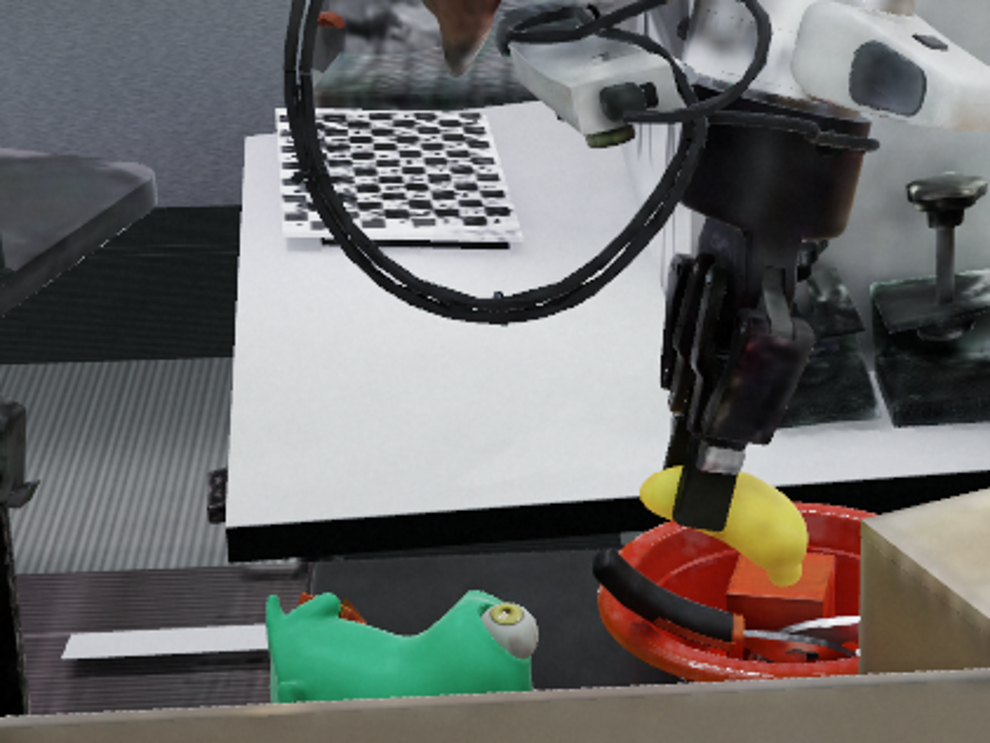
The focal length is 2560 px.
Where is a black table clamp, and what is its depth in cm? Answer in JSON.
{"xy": [946, 370], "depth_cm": 173.4}
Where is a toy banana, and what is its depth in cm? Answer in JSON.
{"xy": [763, 525], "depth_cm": 105.5}
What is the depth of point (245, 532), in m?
1.55
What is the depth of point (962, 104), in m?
0.97
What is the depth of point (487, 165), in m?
2.13
